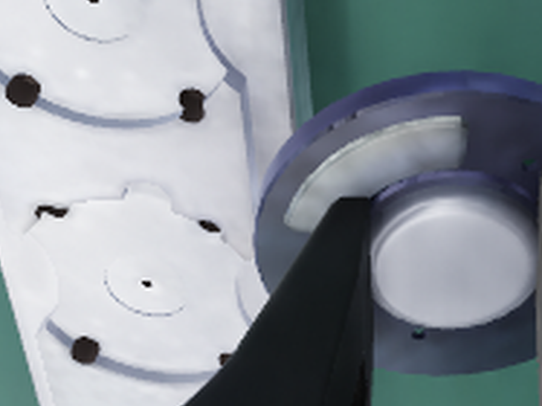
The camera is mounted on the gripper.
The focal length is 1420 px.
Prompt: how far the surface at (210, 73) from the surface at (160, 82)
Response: 0.7 cm

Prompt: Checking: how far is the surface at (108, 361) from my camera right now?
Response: 22.4 cm

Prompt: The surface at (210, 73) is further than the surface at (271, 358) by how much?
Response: 8.1 cm

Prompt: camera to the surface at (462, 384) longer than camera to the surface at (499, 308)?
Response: yes

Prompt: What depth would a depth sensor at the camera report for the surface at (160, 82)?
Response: 18.4 cm

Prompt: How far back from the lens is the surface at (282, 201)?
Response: 13.1 cm

